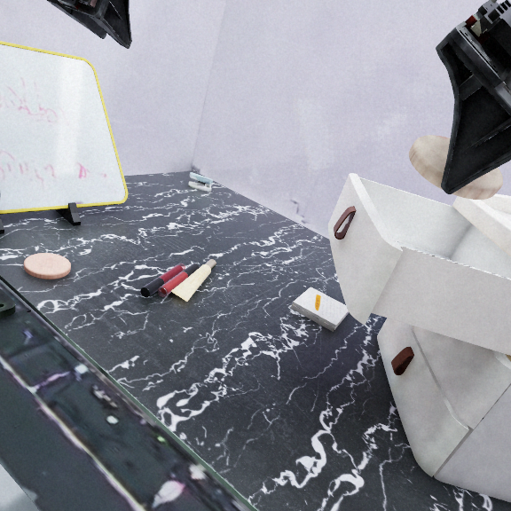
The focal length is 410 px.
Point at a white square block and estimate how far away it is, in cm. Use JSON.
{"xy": [327, 310], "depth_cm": 66.0}
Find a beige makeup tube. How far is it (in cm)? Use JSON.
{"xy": [186, 286], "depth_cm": 61.1}
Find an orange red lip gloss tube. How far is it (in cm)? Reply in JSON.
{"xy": [177, 280], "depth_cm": 61.2}
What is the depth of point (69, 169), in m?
0.715
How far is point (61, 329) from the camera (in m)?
0.477
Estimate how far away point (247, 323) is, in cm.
59.2
